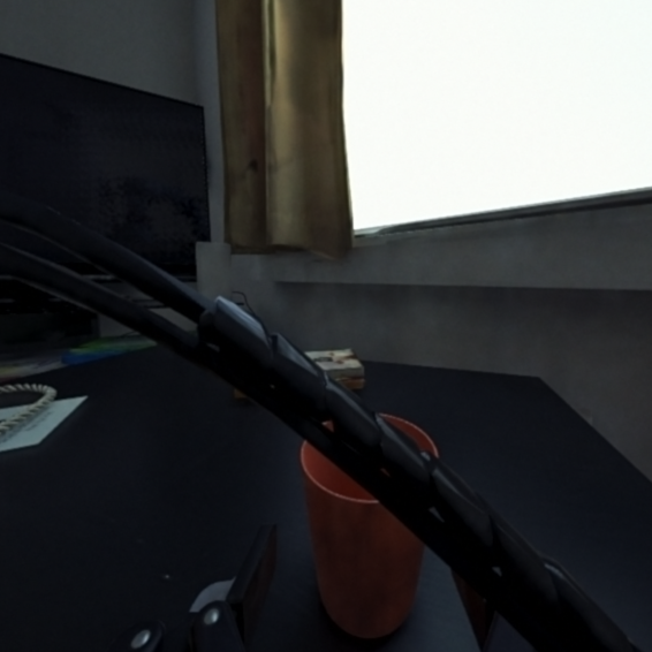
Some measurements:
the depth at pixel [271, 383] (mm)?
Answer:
Depth: 48 millimeters.
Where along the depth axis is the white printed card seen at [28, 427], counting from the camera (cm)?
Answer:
It's 37.8 centimeters away.
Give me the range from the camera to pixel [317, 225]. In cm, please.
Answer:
The depth is 75.4 centimeters.
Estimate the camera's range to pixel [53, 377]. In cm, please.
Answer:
I'd say 56.0 centimeters.
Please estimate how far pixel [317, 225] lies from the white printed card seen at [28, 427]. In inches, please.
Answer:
Roughly 25.6 inches in a straight line.
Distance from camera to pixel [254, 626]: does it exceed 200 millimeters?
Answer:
No
